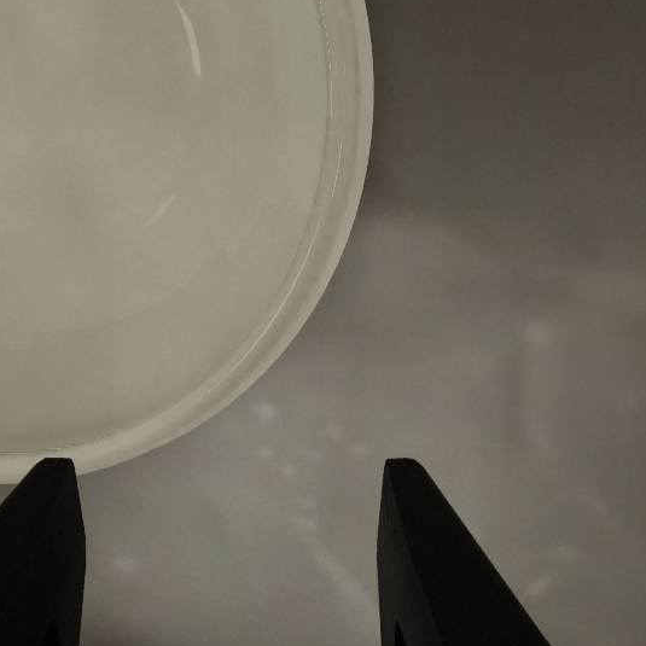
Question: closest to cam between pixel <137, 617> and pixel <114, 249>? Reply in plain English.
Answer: Comparing how far pixel <137, 617> and pixel <114, 249> are from the camera, the nearer is pixel <114, 249>.

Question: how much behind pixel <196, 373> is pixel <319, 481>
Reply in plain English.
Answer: Along the optical axis, pixel <319, 481> is offset behind pixel <196, 373> by 4.4 cm.

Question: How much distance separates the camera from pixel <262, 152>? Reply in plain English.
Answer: The scene depth at pixel <262, 152> is 18.3 cm.

